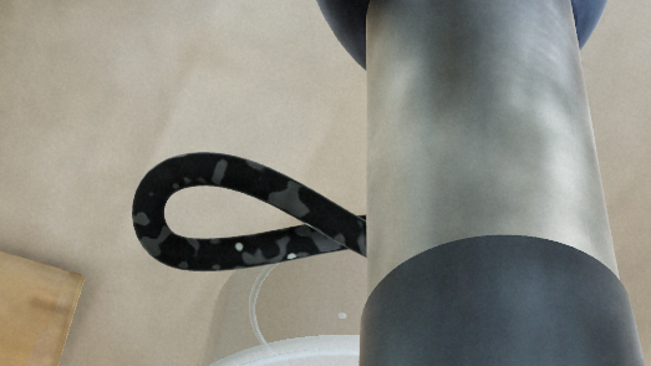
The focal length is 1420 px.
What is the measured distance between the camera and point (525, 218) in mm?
129

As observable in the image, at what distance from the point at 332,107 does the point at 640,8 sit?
69 mm

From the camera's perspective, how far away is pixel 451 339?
0.12 metres

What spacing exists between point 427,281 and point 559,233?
14 mm

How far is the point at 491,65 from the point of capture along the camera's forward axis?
0.14m

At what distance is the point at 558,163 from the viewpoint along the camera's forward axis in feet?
0.45

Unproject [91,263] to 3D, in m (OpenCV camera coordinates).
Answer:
(-0.057, 0.020, 0.350)

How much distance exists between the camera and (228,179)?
177 millimetres

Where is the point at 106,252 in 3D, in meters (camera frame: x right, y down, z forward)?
(-0.053, 0.017, 0.346)

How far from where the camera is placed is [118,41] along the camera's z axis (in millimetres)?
301

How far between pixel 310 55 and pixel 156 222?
0.13 metres

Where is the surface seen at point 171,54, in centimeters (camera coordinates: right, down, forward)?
(-3.2, -2.7, 30.2)

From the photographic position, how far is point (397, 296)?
4.98 inches

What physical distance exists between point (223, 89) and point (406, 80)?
163 millimetres

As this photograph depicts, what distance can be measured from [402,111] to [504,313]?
3.3 cm

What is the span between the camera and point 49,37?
30.2cm

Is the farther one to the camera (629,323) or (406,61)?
(406,61)

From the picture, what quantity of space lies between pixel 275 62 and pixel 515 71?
0.526 feet

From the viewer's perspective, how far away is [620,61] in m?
0.29
